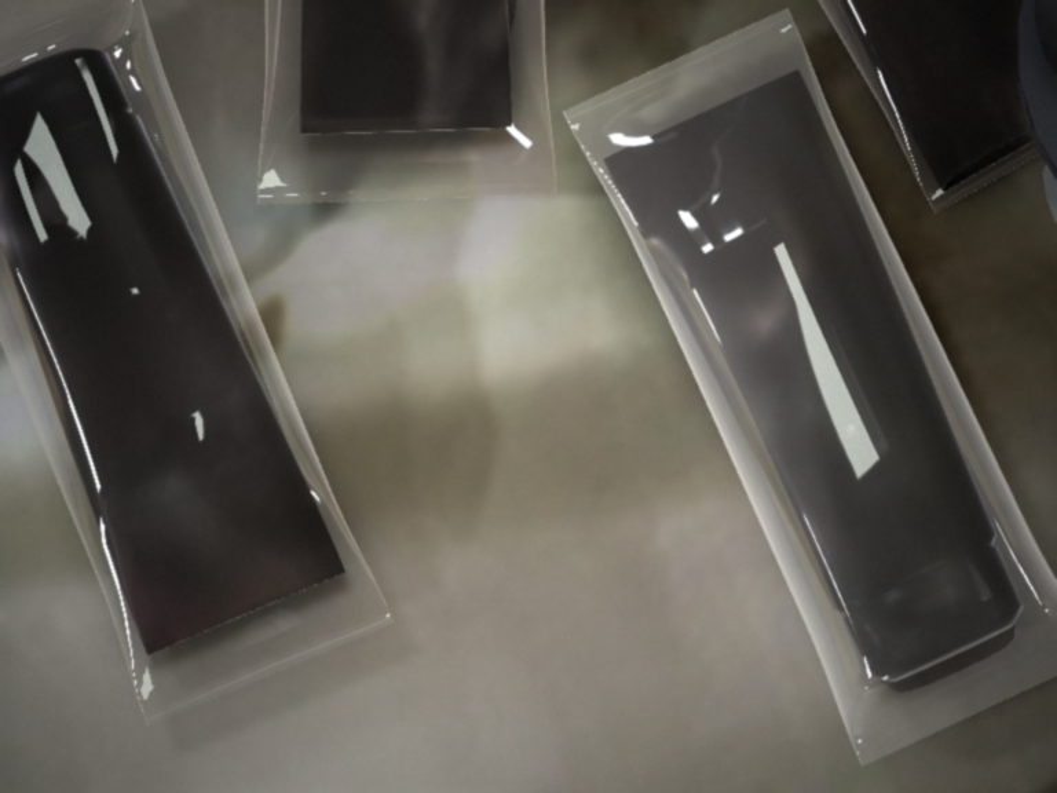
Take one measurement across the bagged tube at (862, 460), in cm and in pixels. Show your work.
True size ≈ 16.5 cm
Edge pixels: (678, 58), (977, 712)
Size in pixels = √((977 − 678)² + (712 − 58)²) = 719 px
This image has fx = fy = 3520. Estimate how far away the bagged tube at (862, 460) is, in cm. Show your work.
Depth = focal length × true size / size in pixels = 3520 × 16.5 / 719 = 80.8 cm
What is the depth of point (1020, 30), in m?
0.56
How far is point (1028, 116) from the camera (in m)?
0.56
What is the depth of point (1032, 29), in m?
0.56
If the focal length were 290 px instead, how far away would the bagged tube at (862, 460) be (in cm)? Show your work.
Depth = focal length × true size / size in pixels = 290 × 16.5 / 719 = 6.7 cm
